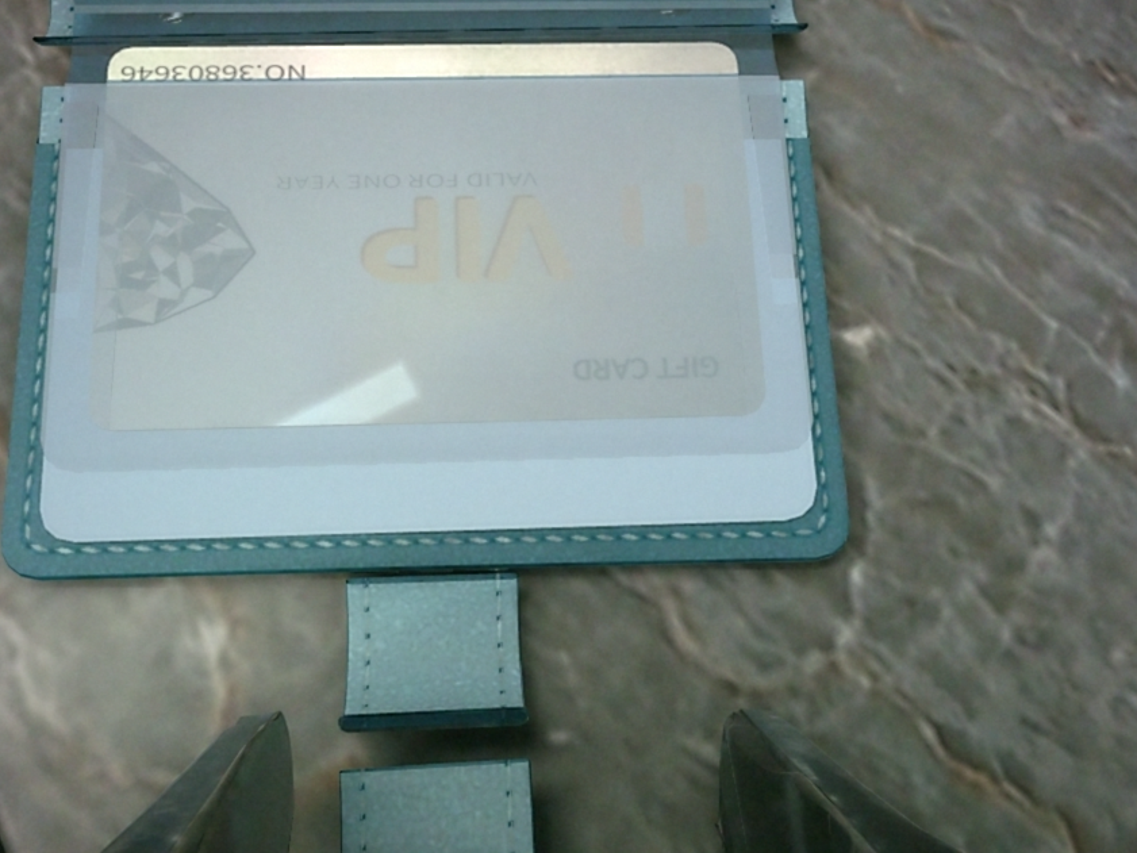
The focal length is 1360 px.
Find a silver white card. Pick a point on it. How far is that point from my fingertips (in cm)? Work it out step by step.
Where the fingertips would meet: at (497, 697), depth ≈ 13.9 cm
Silver white card: at (219, 58), depth ≈ 18.4 cm
Ahead = object depth − fingertip depth = 18.4 − 13.9 = 4.5 cm
Right of the fingertips ≈ -4.0 cm
Down from the fingertips ≈ -7.7 cm
Total distance = √(ahead² + right² + down²) = √(4.5² + (-4.0)² + (-7.7)²) = 9.8 cm
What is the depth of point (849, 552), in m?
0.174
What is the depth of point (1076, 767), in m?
0.167
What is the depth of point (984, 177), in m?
0.192
